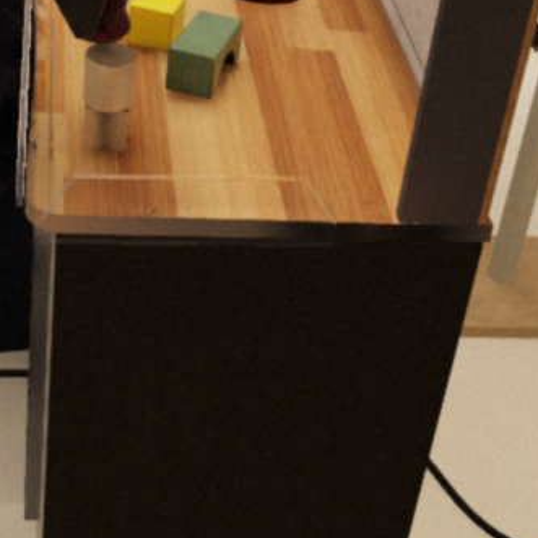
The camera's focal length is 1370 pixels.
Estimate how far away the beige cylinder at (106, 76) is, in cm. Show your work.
True size ~ 2.7 cm
Edge pixels: (84, 75), (134, 78)
Size in the image = sqrt((134 - 84)**2 + (78 - 75)**2) = 50 px
Distance = focal length * true size / size in the image = 1370 * 2.7 / 50 = 74.0 cm
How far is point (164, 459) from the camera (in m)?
0.831
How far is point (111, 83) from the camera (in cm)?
75.0
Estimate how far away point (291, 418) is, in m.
0.822
